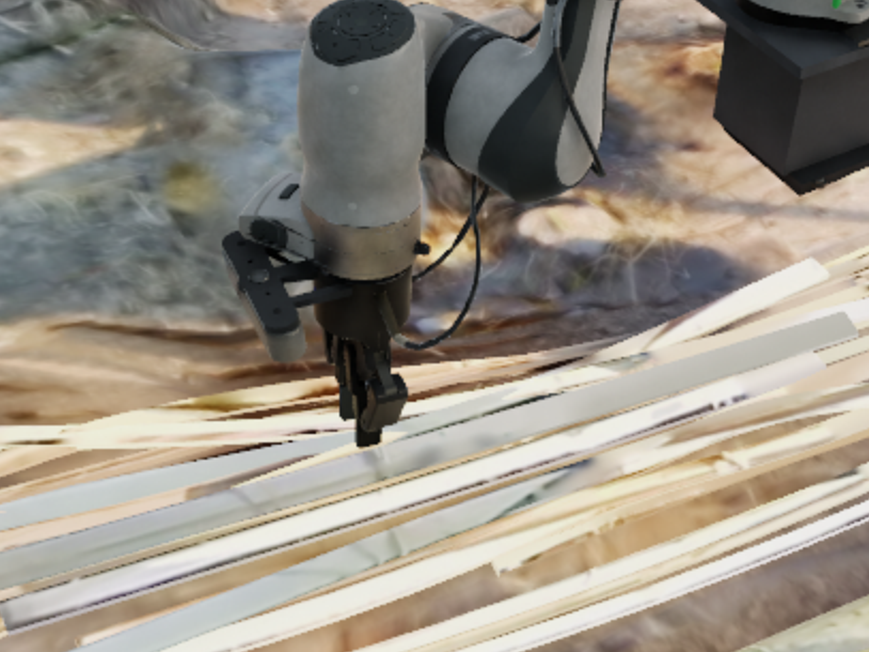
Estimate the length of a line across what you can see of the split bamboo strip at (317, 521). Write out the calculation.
True size ≈ 74.6 cm
Opposite edges: (2, 619), (825, 366)
Size in pixels = sqrt((825 - 2)^2 + (619 - 366)^2) = 861 px
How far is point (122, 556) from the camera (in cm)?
101.8
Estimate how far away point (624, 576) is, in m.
1.103
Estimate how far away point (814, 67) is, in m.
1.308
